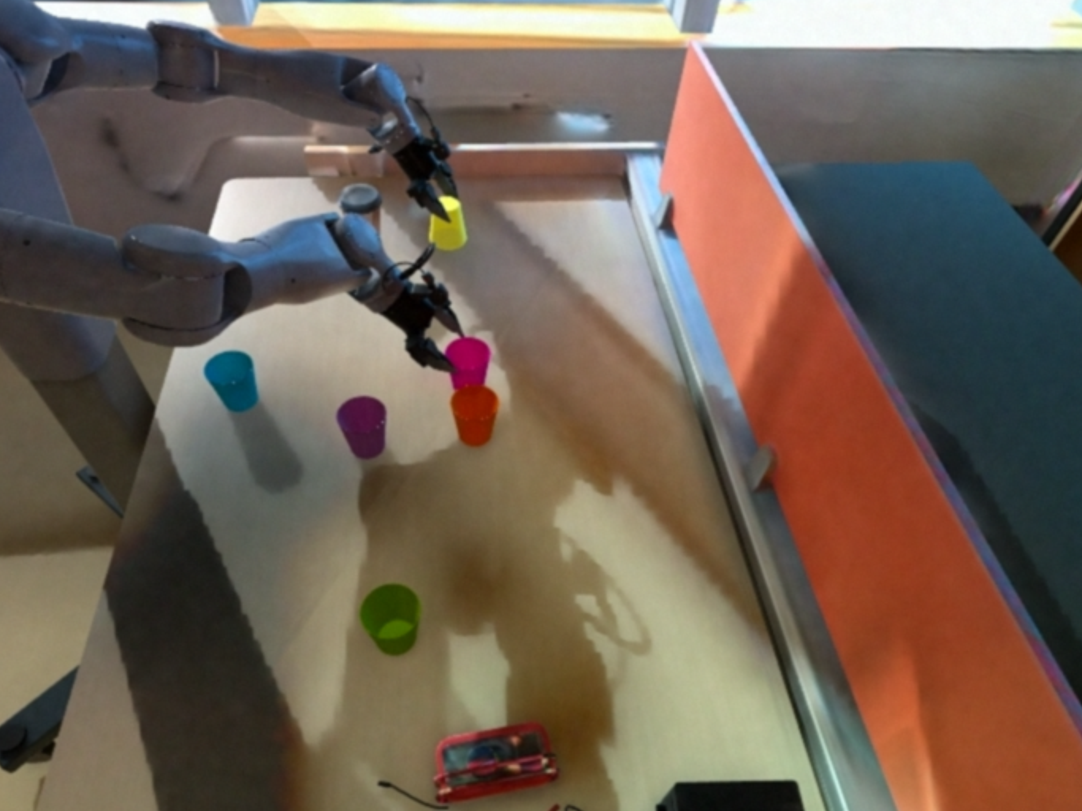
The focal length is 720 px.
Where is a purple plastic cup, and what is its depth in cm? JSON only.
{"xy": [357, 417], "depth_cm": 116.1}
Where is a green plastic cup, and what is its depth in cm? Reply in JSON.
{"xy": [396, 621], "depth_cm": 98.9}
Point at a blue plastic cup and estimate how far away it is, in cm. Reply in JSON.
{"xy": [230, 366], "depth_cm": 120.5}
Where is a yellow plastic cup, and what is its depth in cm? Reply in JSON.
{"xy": [439, 230], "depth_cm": 144.2}
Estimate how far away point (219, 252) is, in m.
0.78
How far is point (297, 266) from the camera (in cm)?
90.0
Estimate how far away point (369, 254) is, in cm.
102.8
